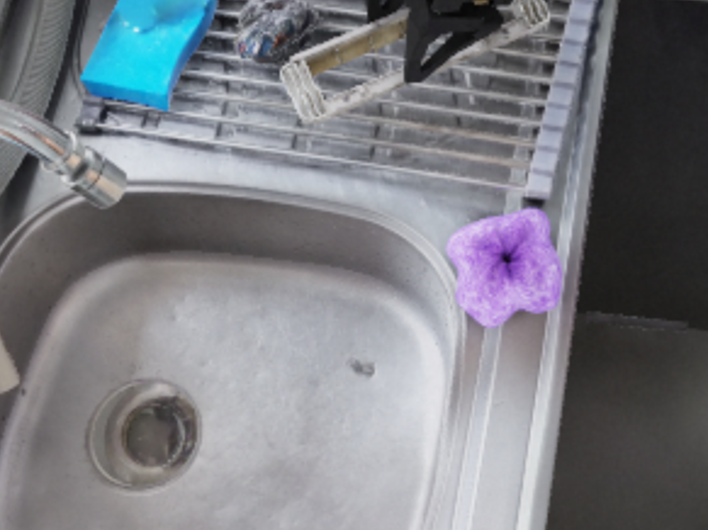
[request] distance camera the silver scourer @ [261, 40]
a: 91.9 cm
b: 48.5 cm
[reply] a
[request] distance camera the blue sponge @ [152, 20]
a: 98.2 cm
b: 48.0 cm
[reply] a
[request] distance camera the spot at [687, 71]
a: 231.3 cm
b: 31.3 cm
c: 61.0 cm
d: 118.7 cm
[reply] d
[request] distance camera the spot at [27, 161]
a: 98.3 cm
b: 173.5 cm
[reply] a
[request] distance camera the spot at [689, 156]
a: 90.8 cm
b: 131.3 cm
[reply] b
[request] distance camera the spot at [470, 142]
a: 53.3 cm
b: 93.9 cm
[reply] b
